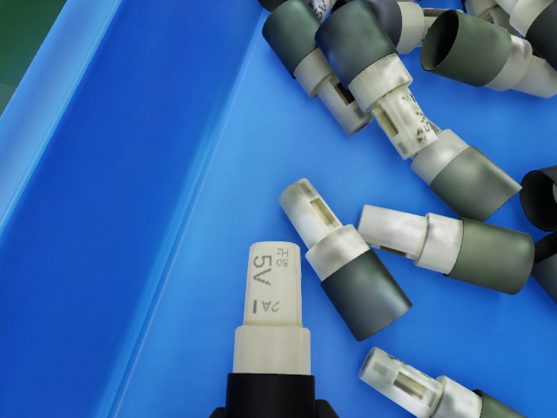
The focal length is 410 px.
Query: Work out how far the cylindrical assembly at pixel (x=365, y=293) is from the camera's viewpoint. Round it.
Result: 13 cm.
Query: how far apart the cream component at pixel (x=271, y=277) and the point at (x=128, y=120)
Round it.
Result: 6 cm.
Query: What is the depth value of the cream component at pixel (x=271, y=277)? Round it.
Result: 11 cm.
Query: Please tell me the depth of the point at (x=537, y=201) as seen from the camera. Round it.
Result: 15 cm.
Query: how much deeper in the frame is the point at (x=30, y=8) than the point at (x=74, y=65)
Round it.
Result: 11 cm.
